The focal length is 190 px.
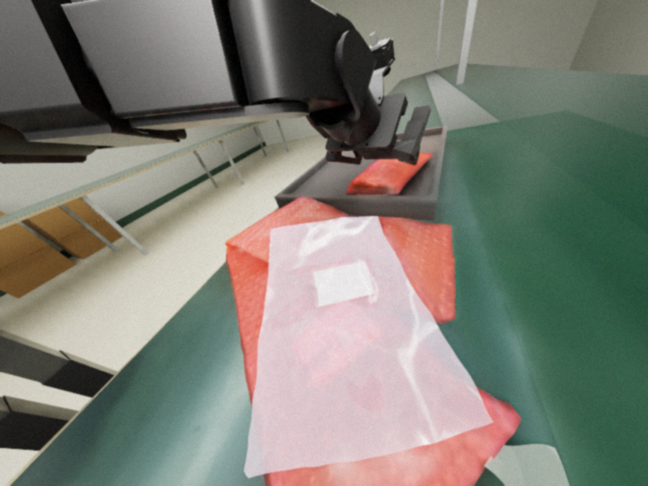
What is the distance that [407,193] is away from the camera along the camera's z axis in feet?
1.000

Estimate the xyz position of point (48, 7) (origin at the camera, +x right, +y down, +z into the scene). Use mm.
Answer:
(-172, -148, 119)

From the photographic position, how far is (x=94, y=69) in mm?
135

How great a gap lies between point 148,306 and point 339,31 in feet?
6.529

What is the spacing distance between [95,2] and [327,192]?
0.306 m

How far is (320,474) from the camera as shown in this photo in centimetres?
11.3

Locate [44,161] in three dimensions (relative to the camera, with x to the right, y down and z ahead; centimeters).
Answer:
(-28.6, -8.3, 19.4)

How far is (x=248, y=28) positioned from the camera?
4.93 inches

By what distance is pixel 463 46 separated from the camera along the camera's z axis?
1094 mm

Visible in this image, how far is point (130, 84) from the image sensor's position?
139 mm

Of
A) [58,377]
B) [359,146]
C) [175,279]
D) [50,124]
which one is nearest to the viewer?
[50,124]

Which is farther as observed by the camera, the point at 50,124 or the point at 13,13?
the point at 50,124

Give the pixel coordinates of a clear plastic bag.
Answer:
(357, 329)

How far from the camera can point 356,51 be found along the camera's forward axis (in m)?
0.164

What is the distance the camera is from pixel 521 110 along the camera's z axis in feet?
1.741

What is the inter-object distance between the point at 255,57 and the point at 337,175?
1.063 ft

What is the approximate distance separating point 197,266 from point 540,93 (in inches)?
89.44

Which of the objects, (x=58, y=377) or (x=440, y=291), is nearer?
(x=440, y=291)
